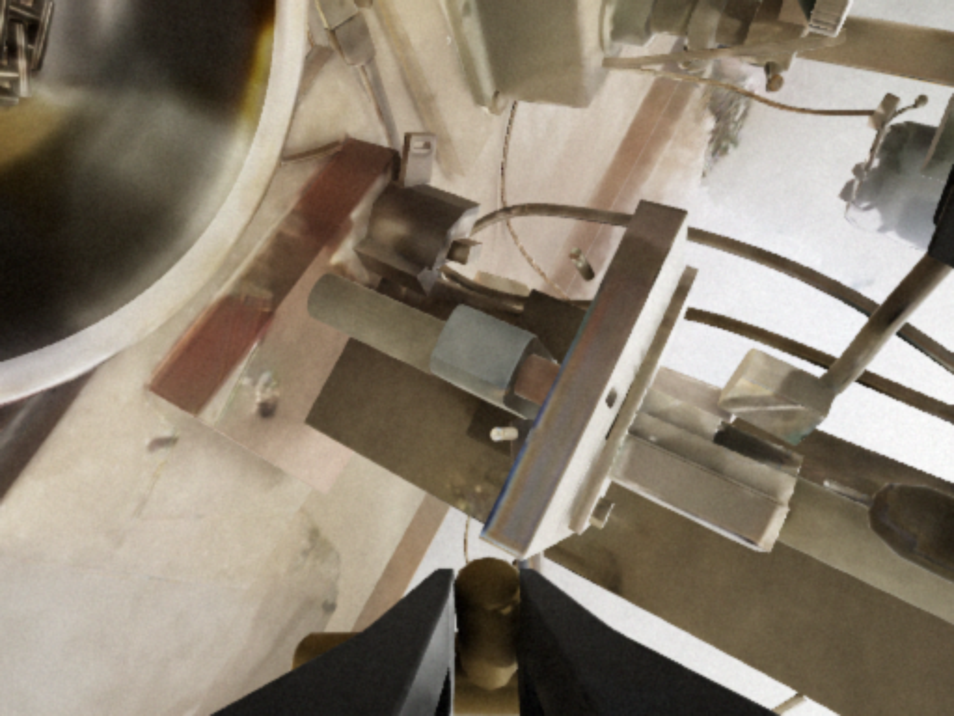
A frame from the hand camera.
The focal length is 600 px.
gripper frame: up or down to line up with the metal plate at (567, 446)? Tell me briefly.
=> Shift down.
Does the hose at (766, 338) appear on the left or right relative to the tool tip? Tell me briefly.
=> From what I can see, right.
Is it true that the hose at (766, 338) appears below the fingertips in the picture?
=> Nope.
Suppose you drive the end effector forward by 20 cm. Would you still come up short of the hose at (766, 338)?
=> yep
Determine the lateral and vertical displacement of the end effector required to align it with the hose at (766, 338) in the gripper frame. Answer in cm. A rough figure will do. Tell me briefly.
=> Go 21 cm right and 2 cm down.
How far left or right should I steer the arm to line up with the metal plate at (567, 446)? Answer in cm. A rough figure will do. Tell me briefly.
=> 4 cm right.
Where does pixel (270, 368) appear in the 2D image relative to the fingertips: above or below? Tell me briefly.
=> Pixel (270, 368) appears above the fingertips in the 2D image.
